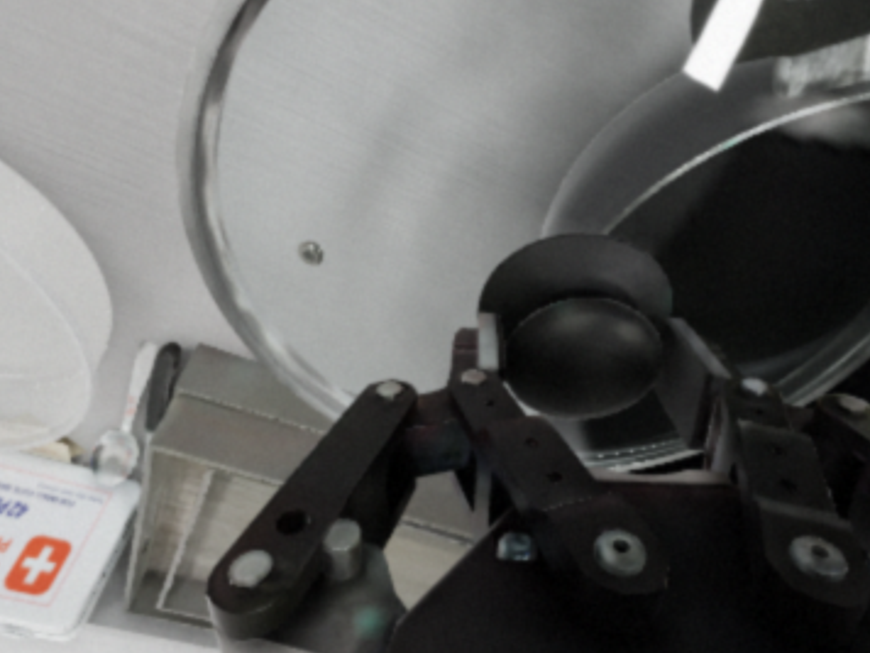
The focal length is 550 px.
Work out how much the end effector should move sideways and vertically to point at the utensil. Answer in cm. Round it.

28cm to the left; 17cm down.

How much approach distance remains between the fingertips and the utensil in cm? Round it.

21cm.

